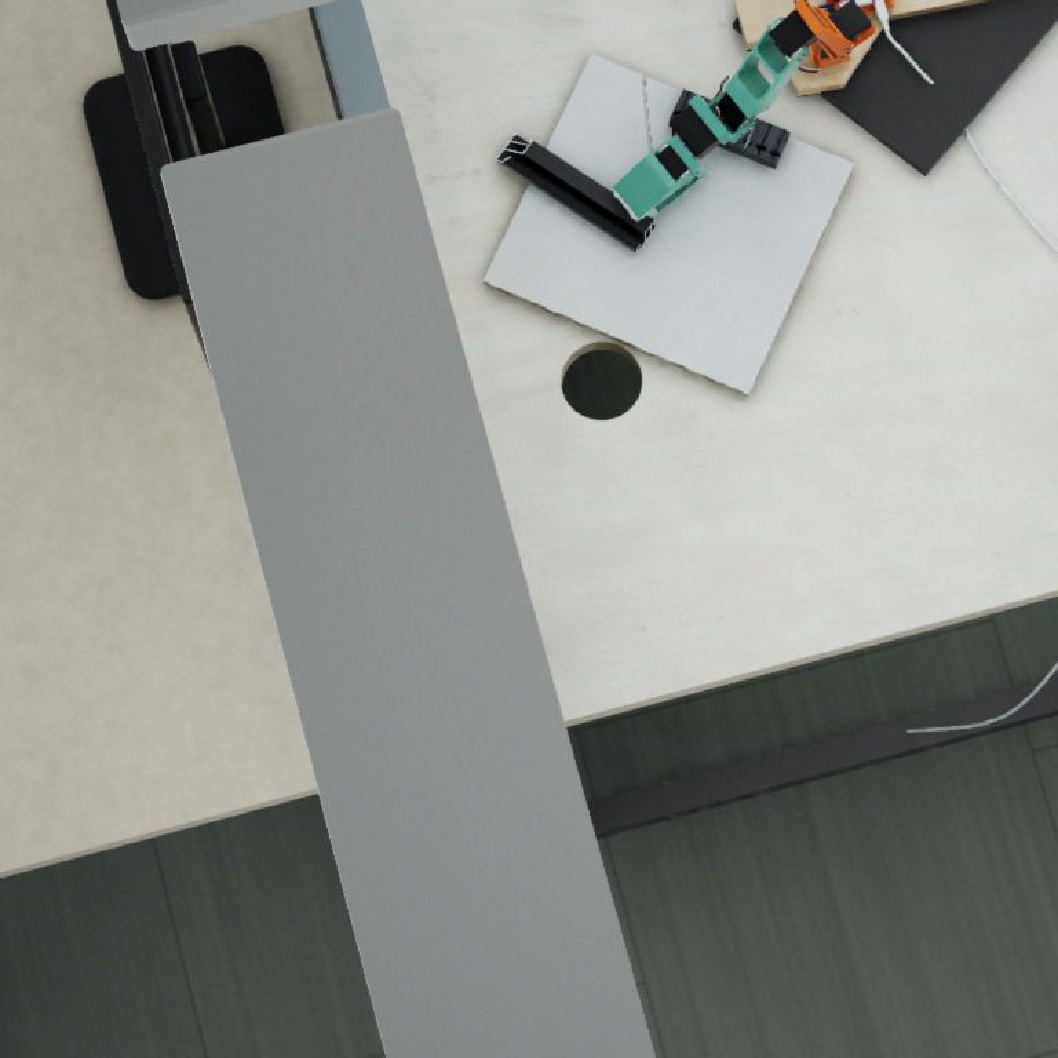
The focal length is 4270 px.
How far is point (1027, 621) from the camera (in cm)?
495.9
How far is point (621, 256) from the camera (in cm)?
426.2
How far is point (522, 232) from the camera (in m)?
4.268
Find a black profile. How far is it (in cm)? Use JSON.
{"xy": [628, 232], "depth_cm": 426.6}
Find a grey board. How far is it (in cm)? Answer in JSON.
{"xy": [772, 222], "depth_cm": 427.2}
